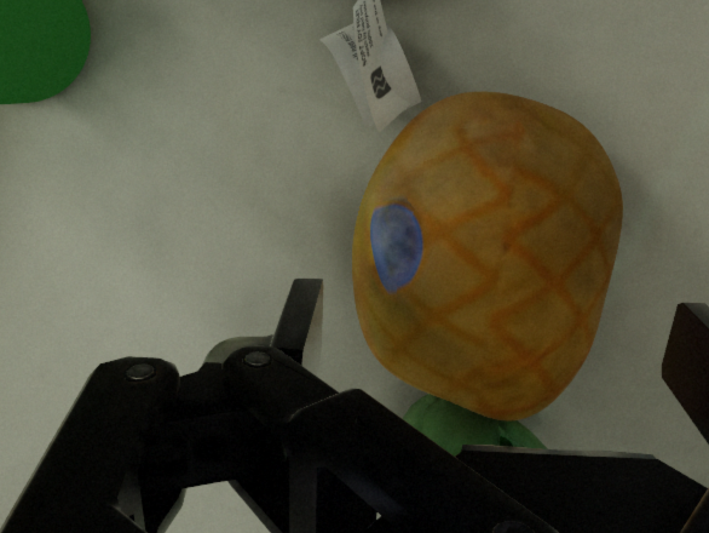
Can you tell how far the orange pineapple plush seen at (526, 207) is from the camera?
162 mm
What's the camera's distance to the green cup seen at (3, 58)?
187 mm
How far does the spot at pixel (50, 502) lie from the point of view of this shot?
81 mm
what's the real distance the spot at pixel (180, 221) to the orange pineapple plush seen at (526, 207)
140 mm
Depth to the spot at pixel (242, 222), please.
250 mm
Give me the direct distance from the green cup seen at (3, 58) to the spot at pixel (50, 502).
149 mm
